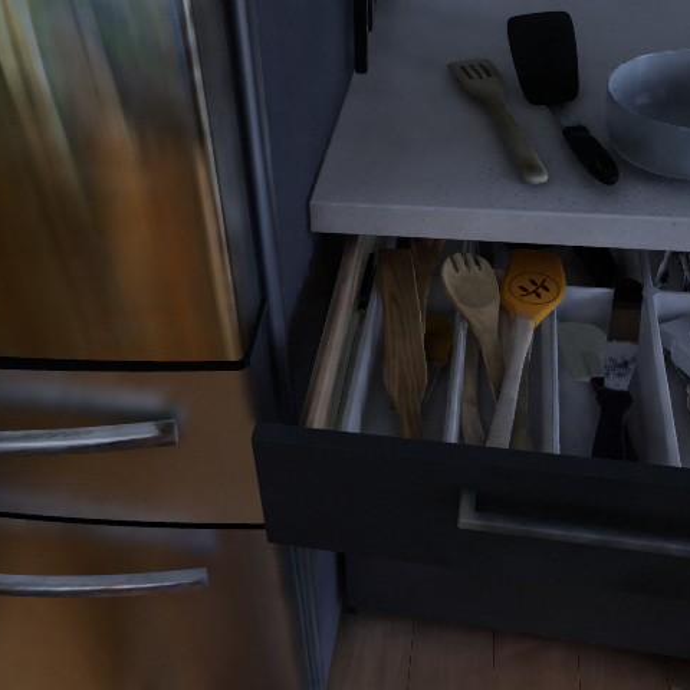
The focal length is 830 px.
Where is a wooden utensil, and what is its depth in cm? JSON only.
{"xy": [407, 381], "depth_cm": 82.4}
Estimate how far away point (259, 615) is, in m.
1.042
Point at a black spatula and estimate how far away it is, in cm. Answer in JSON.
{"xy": [554, 55], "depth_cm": 96.6}
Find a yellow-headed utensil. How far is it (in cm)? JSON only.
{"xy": [534, 273], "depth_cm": 88.5}
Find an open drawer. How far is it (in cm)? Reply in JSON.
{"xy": [387, 499], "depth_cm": 70.0}
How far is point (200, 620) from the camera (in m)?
1.063
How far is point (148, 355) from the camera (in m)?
0.744
